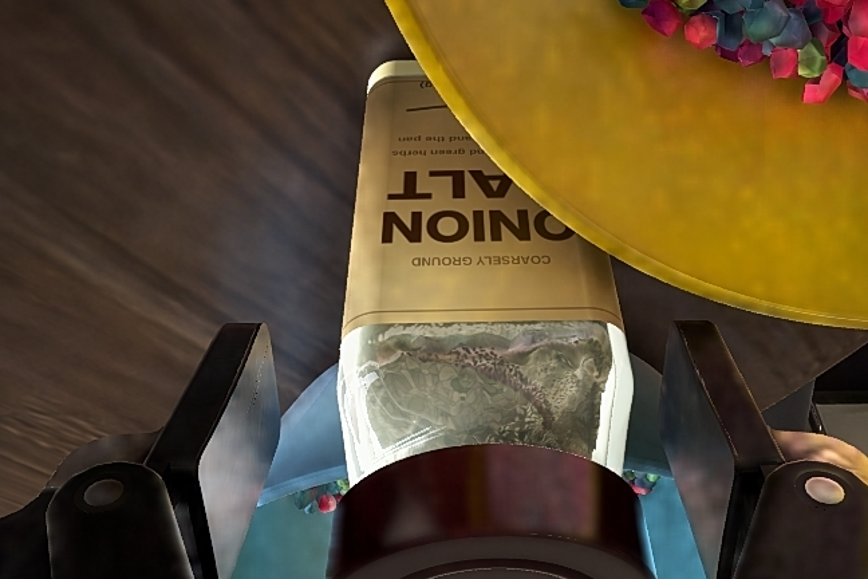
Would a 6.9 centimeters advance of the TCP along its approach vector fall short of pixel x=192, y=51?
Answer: Nope
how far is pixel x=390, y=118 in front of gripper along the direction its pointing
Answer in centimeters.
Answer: 3.0 centimeters
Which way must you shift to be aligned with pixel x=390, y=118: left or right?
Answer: Left
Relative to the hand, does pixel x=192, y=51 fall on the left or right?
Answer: Left
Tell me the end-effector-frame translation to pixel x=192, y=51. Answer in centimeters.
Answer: 5.5 centimeters left, 4.1 centimeters up and 5.0 centimeters forward
